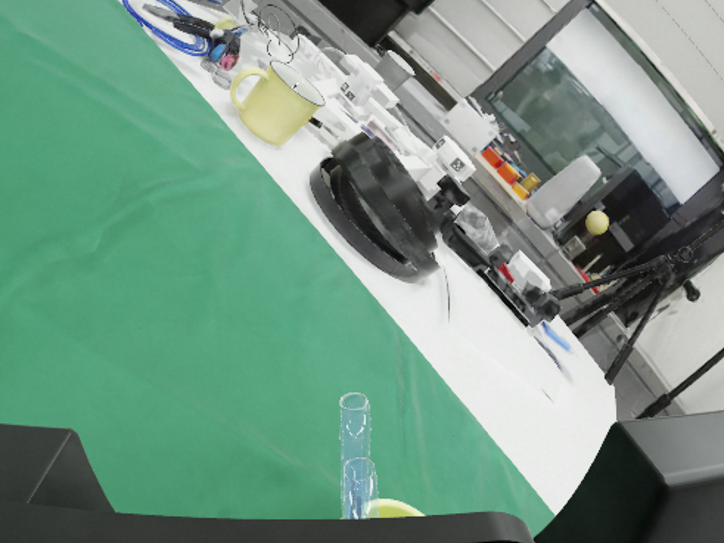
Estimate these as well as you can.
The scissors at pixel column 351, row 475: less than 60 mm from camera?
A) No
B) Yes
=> A)
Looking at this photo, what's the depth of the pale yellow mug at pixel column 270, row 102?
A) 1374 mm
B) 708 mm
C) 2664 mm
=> B)
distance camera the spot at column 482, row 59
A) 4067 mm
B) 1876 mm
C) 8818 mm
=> B)
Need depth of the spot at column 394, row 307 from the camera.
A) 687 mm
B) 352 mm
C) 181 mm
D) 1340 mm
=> A)
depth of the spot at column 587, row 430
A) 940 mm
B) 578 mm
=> A)
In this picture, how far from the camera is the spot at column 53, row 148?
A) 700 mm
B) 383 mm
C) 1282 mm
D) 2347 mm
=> B)
